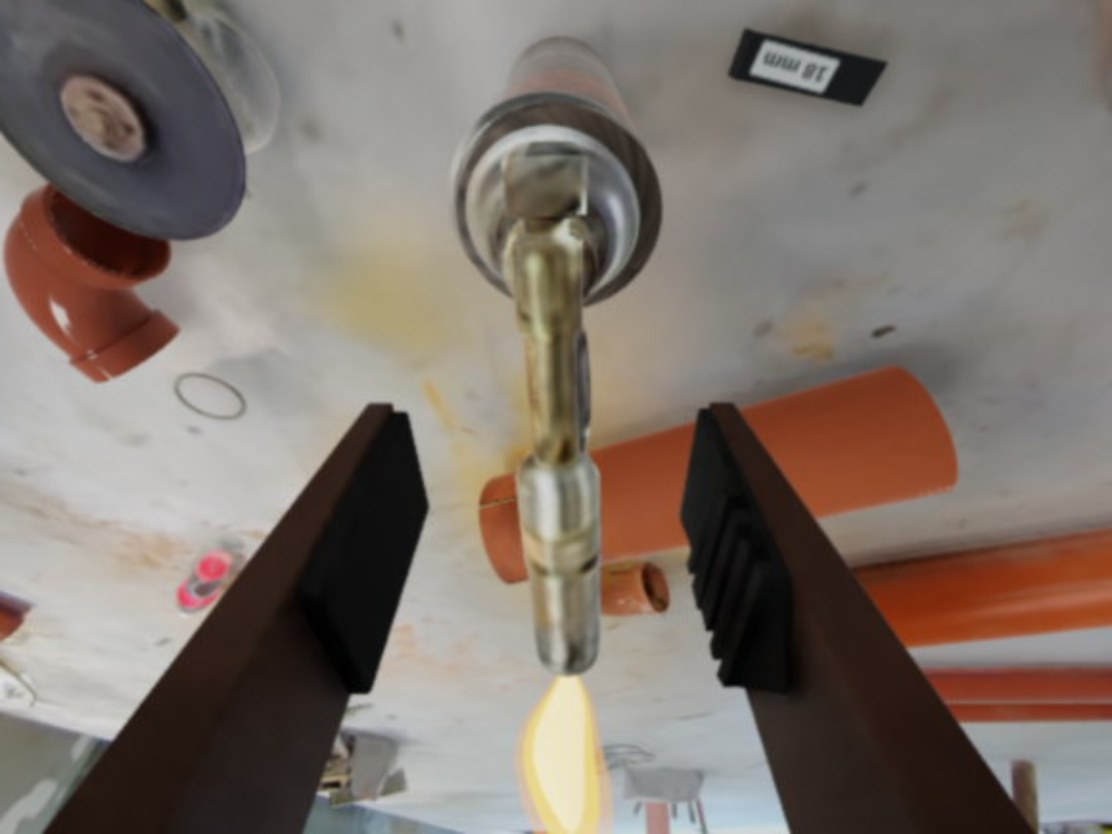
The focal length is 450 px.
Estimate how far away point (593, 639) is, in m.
0.15
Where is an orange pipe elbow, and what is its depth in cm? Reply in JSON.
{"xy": [64, 250], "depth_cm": 25.8}
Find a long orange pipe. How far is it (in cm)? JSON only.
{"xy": [907, 591], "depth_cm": 57.7}
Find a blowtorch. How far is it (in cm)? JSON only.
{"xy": [514, 211], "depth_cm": 9.4}
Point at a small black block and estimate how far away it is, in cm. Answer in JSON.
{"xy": [846, 77], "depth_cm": 24.3}
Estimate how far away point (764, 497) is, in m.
0.06
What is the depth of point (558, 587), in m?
0.13
